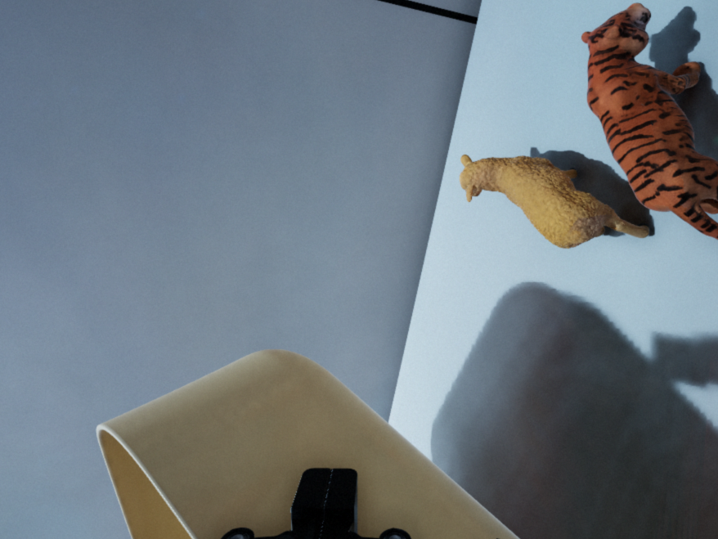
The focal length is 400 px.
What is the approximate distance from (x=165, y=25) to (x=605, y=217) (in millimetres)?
285

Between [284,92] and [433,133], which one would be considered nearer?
[284,92]

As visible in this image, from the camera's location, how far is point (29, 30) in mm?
244

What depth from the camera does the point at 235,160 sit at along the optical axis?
31.3cm

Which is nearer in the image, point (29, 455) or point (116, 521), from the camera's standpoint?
point (29, 455)

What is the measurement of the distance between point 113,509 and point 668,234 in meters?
0.564

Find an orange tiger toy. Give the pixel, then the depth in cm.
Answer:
(634, 123), 14.3 cm

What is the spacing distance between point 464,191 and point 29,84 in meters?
0.306

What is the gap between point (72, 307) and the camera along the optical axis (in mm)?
333

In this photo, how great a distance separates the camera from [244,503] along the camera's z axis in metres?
0.125

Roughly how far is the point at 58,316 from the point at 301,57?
0.278m

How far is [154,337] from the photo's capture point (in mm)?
368

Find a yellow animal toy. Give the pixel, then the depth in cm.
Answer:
(548, 190), 18.3 cm

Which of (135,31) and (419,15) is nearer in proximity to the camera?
(135,31)

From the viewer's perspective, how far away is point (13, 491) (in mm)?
404

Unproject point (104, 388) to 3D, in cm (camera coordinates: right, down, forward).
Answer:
(-22.8, 10.6, 37.8)

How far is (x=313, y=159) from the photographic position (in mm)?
330

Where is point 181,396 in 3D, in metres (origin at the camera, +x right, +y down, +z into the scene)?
(-0.067, 0.048, 0.159)

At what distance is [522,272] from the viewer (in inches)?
10.64
